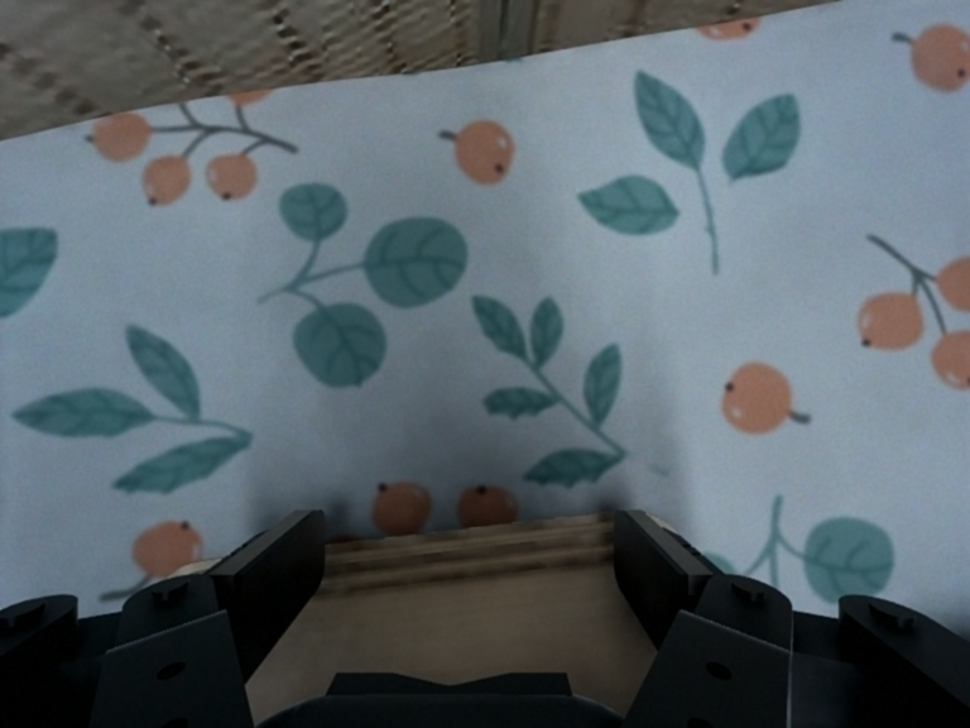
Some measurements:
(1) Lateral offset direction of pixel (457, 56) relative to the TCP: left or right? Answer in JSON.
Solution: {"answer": "left"}
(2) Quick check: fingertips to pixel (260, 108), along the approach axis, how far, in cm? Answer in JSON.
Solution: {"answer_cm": 1.2}
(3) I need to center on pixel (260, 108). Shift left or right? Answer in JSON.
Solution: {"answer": "left"}
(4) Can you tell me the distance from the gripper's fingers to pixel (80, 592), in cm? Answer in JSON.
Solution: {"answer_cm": 13.8}
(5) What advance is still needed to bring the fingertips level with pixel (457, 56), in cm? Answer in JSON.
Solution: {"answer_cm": 23.7}
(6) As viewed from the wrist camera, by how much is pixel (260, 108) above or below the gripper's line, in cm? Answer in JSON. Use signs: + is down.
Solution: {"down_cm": -14.1}
